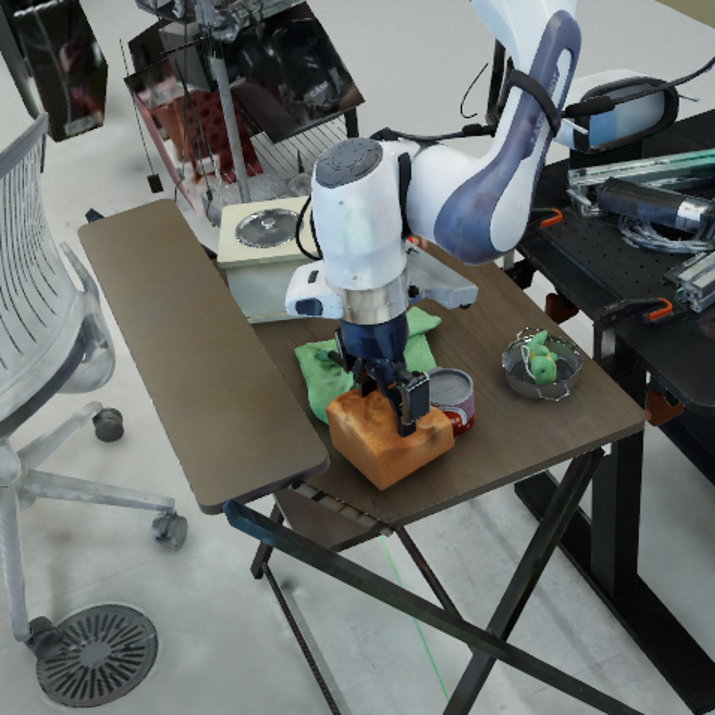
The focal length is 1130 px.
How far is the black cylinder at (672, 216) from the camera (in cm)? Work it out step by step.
Actual size ~ 8.7 cm
Edges: (667, 252), (676, 191)
Apparent size = sqrt((676 - 667)**2 + (252 - 191)**2) = 62 px
Depth = focal length * actual size / apparent size = 1130 * 8.7 / 62 = 158.6 cm
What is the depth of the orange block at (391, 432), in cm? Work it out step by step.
Actual size ~ 10.4 cm
Edges: (368, 394), (415, 471)
Apparent size = sqrt((415 - 368)**2 + (471 - 394)**2) = 90 px
Depth = focal length * actual size / apparent size = 1130 * 10.4 / 90 = 130.6 cm
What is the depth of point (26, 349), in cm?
191.1
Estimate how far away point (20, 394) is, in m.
1.88
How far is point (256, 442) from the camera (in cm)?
122.4
